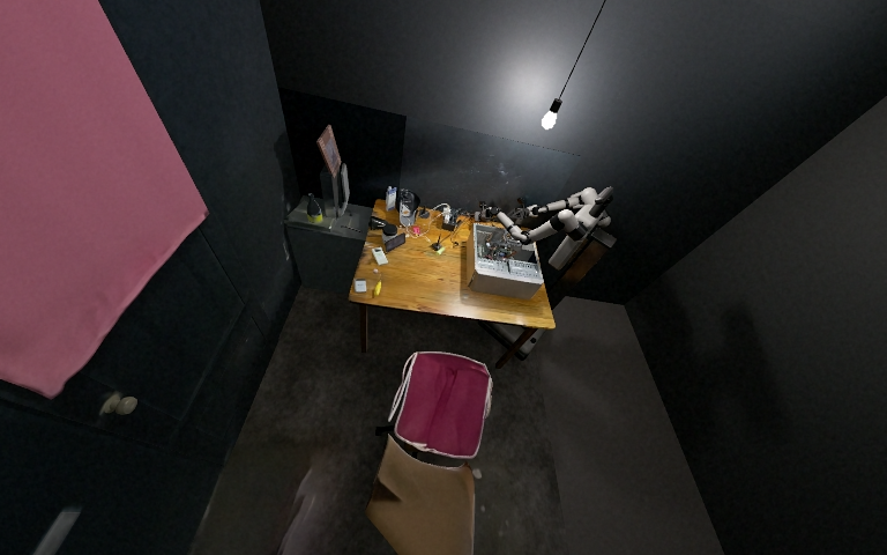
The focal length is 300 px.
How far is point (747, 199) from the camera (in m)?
2.067
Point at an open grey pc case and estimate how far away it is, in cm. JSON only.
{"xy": [516, 271], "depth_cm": 177.4}
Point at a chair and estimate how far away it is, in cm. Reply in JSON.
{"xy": [422, 523], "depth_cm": 98.0}
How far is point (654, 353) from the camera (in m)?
2.676
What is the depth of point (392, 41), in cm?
144.8
